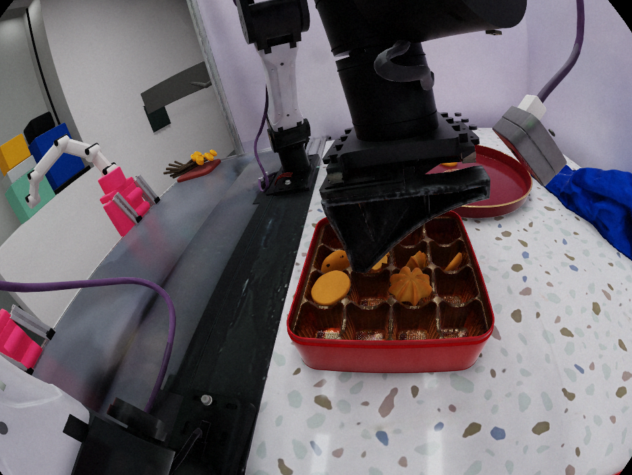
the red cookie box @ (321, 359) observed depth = 22.5 centimeters.
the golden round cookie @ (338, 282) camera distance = 26.6 centimeters.
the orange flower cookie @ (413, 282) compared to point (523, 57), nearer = The orange flower cookie @ (413, 282).
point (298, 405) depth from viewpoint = 21.5 centimeters.
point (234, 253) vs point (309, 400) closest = Point (309, 400).
